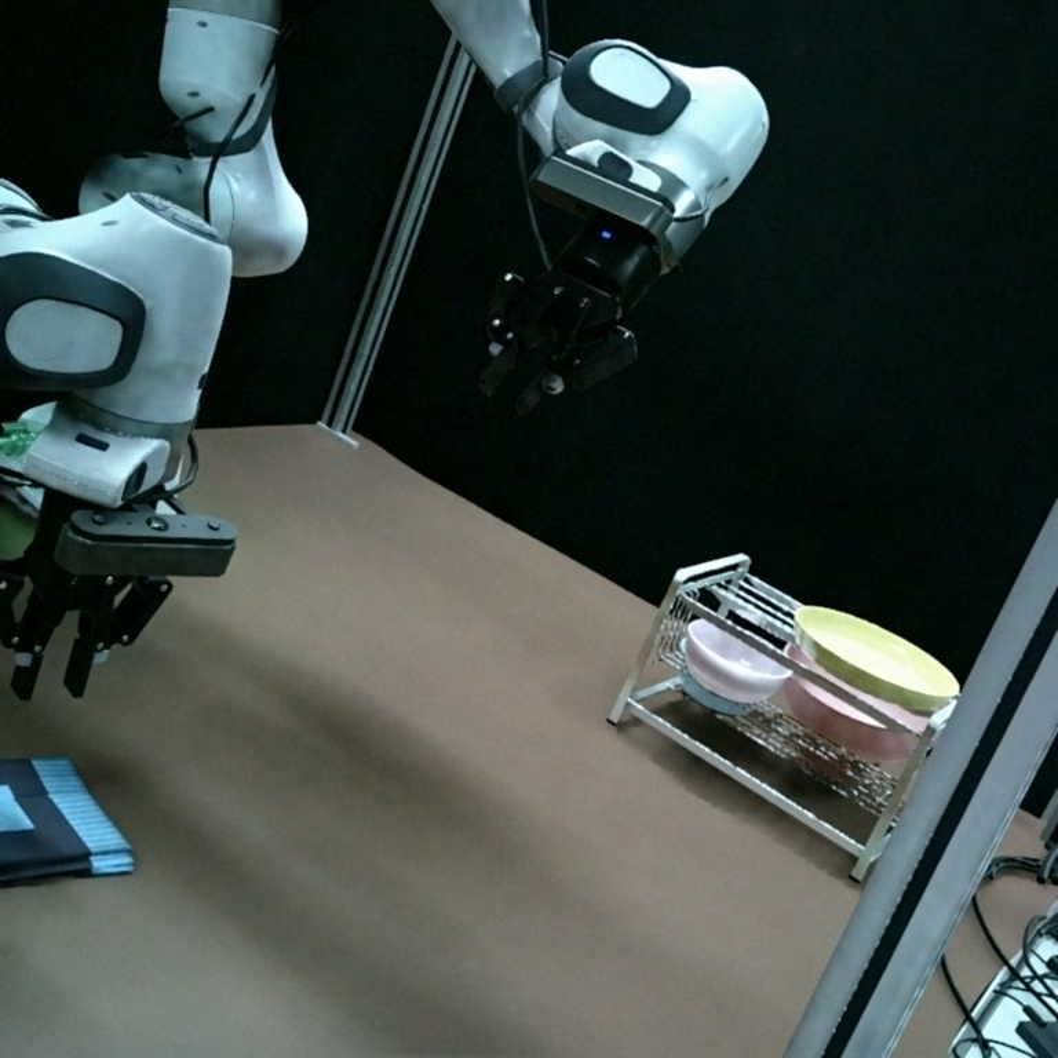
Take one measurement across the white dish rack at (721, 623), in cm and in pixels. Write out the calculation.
Physical span ≈ 31.0 cm
Opposite edges: (653, 623), (907, 788)
Apparent span = √((907 − 653)² + (788 − 623)²) = 303 px
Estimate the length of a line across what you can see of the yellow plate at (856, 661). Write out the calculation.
Physical span ≈ 17.3 cm
Opposite edges: (793, 621), (950, 699)
Apparent span = √((950 − 793)² + (699 − 621)²) = 175 px
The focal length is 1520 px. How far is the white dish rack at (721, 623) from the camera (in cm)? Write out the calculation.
Distance = focal length × physical span ÷ apparent span = 1520 × 31.0 ÷ 303 = 155.5 cm
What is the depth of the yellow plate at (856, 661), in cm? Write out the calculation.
Distance = focal length × physical span ÷ apparent span = 1520 × 17.3 ÷ 175 = 150.3 cm
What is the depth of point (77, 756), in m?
1.217
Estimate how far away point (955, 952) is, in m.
1.456
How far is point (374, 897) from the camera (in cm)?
118.8
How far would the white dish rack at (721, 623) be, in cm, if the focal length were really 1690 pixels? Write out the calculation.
Distance = focal length × physical span ÷ apparent span = 1690 × 31.0 ÷ 303 = 172.9 cm
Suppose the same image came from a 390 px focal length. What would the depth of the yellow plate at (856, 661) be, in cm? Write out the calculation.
Distance = focal length × physical span ÷ apparent span = 390 × 17.3 ÷ 175 = 38.6 cm
